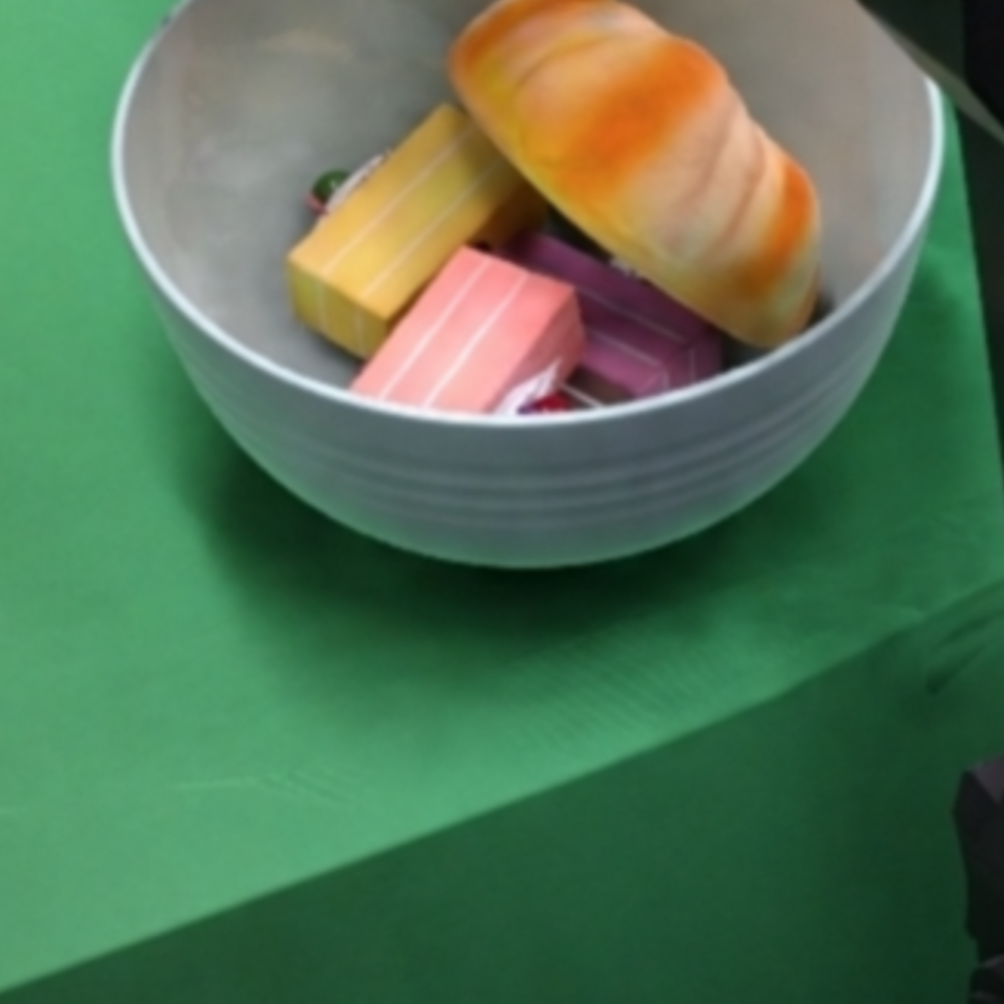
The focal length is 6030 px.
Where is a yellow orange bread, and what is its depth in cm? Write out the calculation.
Pixel: (695, 219)
Opposite edges: (582, 229), (728, 83)
Apparent size = sqrt((728 - 582)^2 + (229 - 83)^2) = 206 px
Real size: about 5.1 cm
Depth = focal length * real size / apparent size = 6030 * 5.1 / 206 = 149.3 cm
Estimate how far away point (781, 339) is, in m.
1.472
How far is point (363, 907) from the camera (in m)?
1.416
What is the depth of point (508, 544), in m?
1.411
